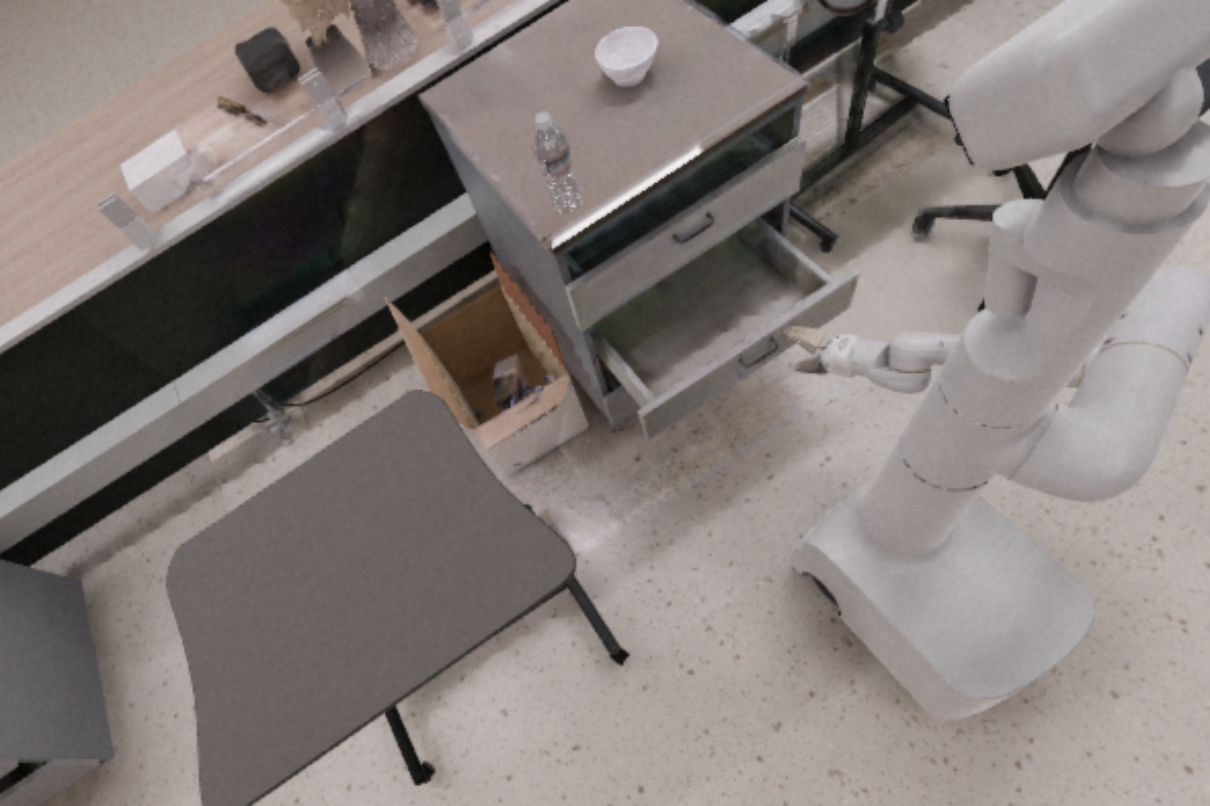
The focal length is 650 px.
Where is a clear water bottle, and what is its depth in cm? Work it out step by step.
Pixel: (546, 152)
Endpoints: (539, 113), (572, 210)
Span in pixels = sqrt((572 - 539)^2 + (210 - 113)^2) = 102 px
Real span: about 19.3 cm
Depth = focal length * real span / span in pixels = 650 * 19.3 / 102 = 123.0 cm
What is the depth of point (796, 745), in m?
1.560
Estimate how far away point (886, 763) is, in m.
1.503
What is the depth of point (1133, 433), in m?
0.898
